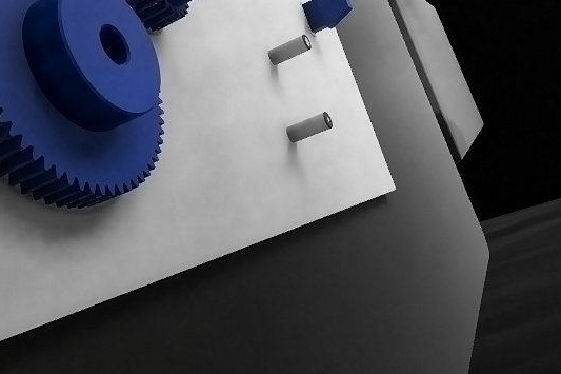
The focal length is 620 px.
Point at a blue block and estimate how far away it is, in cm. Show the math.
Position in the image: (317, 17)
Edges: (306, 18), (349, 2)
Apparent size = √((349 - 306)² + (18 - 2)²) = 46 px
Actual size ≈ 2.7 cm
Depth = focal length · actual size / apparent size = 620 · 2.7 / 46 = 36.4 cm
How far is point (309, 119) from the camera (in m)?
0.265
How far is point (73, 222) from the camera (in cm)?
13.5
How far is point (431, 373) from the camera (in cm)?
34.2
